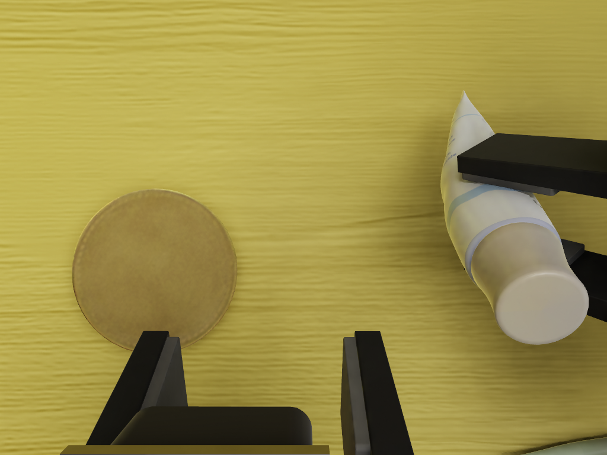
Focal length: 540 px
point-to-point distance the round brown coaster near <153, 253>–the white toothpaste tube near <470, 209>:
20.5 cm
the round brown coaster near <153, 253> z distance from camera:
32.8 cm
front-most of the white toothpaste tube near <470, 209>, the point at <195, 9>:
The white toothpaste tube near <470, 209>
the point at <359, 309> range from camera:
33.1 cm
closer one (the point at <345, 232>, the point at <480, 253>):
The point at <480, 253>
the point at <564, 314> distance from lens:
15.3 cm
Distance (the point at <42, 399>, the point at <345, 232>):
21.0 cm
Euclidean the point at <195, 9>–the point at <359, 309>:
21.3 cm
